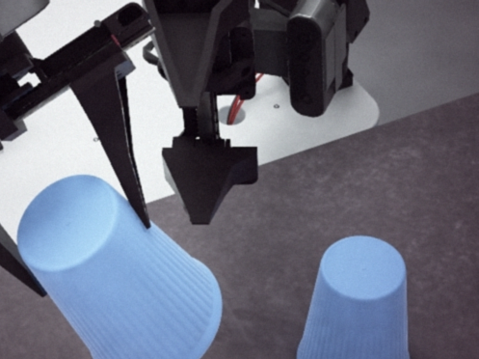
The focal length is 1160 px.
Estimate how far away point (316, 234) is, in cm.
90.8
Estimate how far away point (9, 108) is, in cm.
56.3
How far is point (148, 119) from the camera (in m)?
1.02
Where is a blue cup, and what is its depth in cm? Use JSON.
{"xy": [357, 341], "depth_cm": 75.5}
